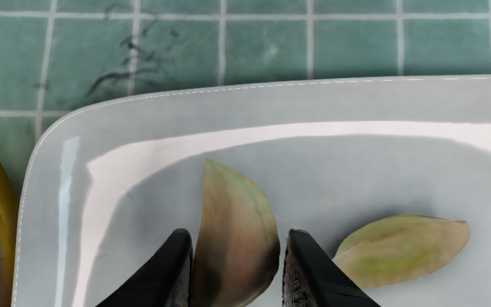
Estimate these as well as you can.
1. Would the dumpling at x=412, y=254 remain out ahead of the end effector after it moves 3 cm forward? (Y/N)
N
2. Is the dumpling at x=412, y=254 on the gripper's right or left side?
Right
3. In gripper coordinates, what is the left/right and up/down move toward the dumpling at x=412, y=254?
Right: 6.2 cm, down: 1.3 cm
